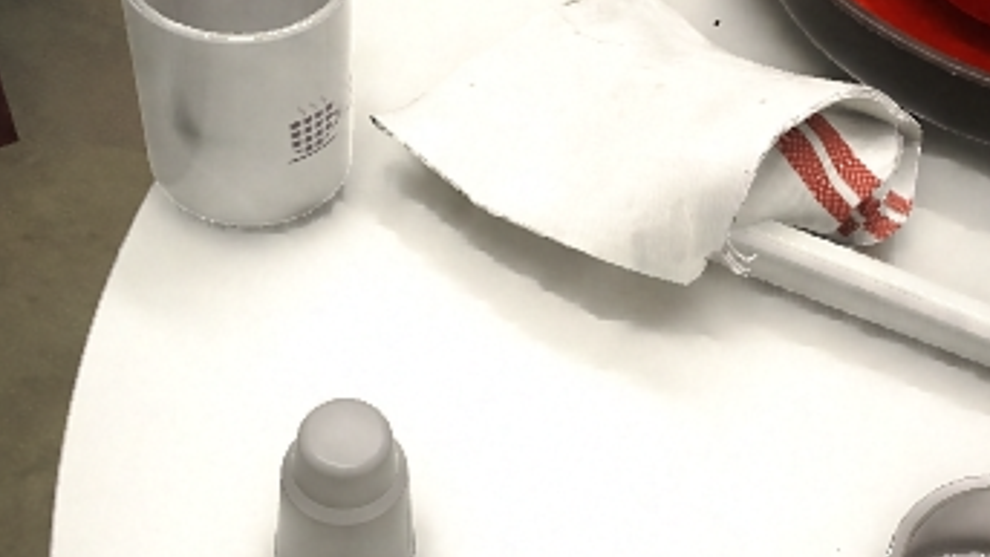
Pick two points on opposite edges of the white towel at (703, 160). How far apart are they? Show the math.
Actual size ≈ 18.0 cm
Opposite edges: (481, 54), (873, 242)
Size in the image = √((873 - 481)² + (242 - 54)²) = 435 px
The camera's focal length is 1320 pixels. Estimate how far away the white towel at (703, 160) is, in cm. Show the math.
Depth = focal length × actual size / size in the image = 1320 × 18.0 / 435 = 54.6 cm
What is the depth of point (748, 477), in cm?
48.1
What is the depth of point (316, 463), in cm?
38.3
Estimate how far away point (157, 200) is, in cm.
52.9
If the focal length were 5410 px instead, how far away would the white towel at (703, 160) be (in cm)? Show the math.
Depth = focal length × actual size / size in the image = 5410 × 18.0 / 435 = 223.9 cm
